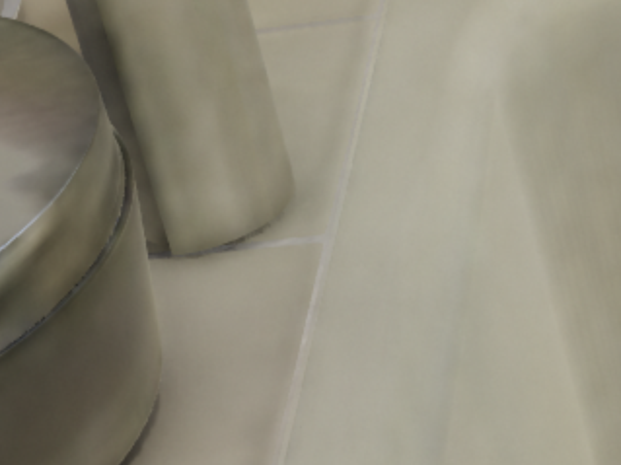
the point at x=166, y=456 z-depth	23 inches.
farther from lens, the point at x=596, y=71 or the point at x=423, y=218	The point at x=596, y=71.
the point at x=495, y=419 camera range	26 inches.
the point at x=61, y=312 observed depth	22 inches.
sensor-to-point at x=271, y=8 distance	30 inches.
